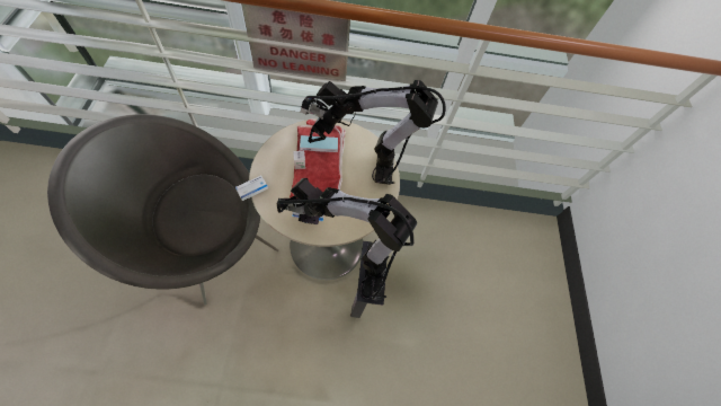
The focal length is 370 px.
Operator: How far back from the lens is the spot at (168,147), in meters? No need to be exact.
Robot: Roughly 1.7 m.
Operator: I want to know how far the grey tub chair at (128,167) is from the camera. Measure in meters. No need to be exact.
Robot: Roughly 1.6 m.
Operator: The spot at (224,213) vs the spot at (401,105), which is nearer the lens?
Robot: The spot at (401,105).
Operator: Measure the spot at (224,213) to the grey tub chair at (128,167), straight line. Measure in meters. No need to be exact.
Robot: Roughly 0.4 m.
